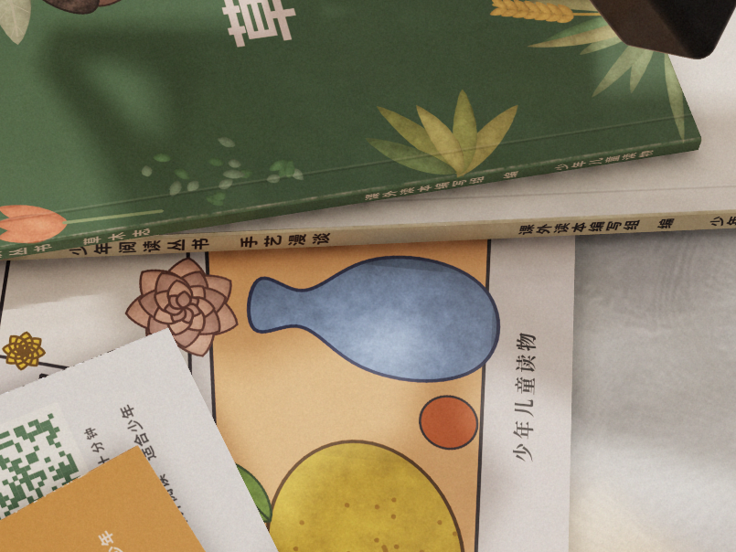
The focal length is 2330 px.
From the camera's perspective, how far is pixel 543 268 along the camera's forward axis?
1.930ft

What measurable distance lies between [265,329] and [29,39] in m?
0.097

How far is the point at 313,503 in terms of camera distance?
1.811ft

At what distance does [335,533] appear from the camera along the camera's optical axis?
0.549m

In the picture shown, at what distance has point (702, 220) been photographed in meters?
0.592

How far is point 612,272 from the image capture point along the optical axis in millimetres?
599

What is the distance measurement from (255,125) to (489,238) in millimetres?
65

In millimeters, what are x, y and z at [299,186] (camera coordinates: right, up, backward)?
(-17, 22, -573)

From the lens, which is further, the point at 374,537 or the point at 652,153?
the point at 652,153

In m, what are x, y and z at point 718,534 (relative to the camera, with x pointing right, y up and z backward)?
(0.085, -0.063, -0.566)

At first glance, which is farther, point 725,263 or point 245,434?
point 725,263

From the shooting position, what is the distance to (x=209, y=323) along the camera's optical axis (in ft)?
1.877

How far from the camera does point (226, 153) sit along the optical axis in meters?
0.577

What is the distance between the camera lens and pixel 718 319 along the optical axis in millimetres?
595

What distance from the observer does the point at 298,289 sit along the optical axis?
0.579 metres

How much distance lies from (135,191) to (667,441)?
5.70 inches

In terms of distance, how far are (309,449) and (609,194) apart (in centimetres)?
10.2

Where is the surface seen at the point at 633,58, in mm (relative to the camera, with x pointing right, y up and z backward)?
(69, 57, -605)

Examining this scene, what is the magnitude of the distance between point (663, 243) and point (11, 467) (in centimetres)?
17.9

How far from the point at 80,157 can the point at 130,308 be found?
3.9 centimetres
